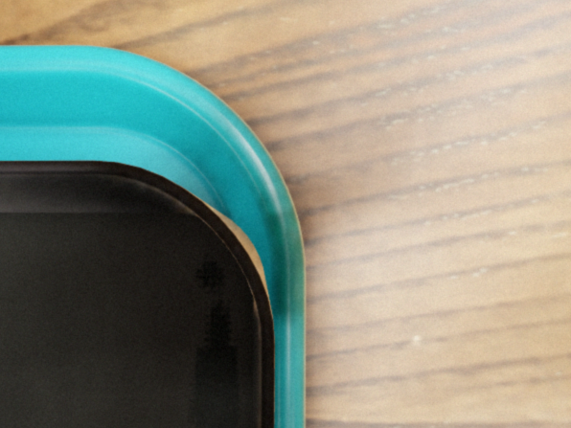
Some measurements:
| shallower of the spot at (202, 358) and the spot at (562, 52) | the spot at (202, 358) |
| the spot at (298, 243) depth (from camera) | 13cm |
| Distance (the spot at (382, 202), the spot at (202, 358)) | 6cm |
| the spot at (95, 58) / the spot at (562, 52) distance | 10cm |
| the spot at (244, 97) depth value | 15cm |
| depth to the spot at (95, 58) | 13cm |
